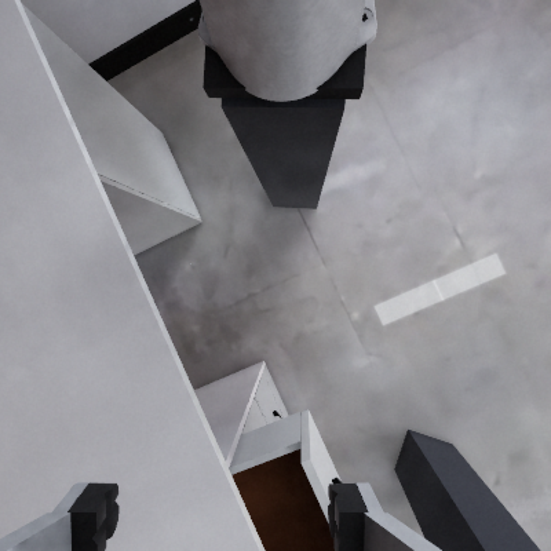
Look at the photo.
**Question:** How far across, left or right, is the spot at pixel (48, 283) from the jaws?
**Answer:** 25.0 cm to the left

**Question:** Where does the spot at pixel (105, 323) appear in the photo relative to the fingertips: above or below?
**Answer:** above

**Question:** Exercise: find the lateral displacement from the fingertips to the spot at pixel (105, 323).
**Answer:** 17.6 cm to the left

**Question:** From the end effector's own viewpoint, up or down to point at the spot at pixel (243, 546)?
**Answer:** down

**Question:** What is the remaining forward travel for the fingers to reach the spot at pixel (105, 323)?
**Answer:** 29.8 cm

